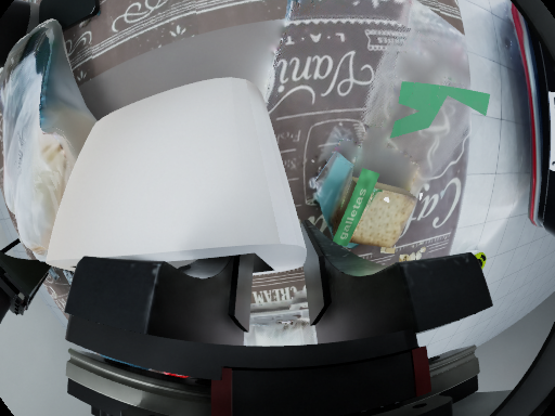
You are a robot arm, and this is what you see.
Query: is the crackers at pixel <415, 146> more distant from the lens than the white container at pixel <182, 189>
Yes or no?
Result: yes
Query: I need to know if the spot at <368, 210> is closer than 300mm to the camera. Yes or no?
Result: yes
Query: How far off is the spot at <229, 140> from whoever took this picture? Give it in mm.
Result: 87mm
Query: Could you check which is nearer to the camera, the spot at <219, 197> or the spot at <256, 395>?
Result: the spot at <256, 395>
Query: How far off is the spot at <229, 140> from the white container at pixel <182, 189>? Give it in mm.
Result: 27mm
Query: Find the depth of the spot at <207, 249>. Give it in mm.
Result: 69mm
Query: distance from camera to the spot at <275, 373>? Give it in mm.
Result: 25mm
